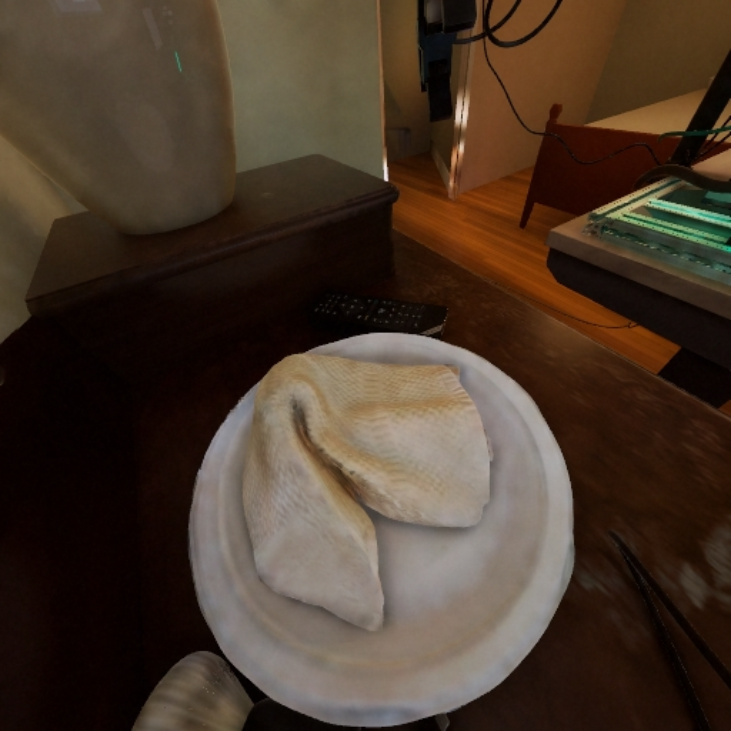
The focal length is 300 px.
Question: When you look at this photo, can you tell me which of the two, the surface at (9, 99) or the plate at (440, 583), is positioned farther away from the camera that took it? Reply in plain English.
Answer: Of the surface at (9, 99) and the plate at (440, 583), the one with the larger depth is the surface at (9, 99).

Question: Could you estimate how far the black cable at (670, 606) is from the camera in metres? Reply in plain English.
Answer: The range from the camera to the black cable at (670, 606) is 0.118 m.

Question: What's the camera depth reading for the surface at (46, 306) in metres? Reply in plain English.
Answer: From the viewpoint of this photo, the surface at (46, 306) is 0.253 m away.

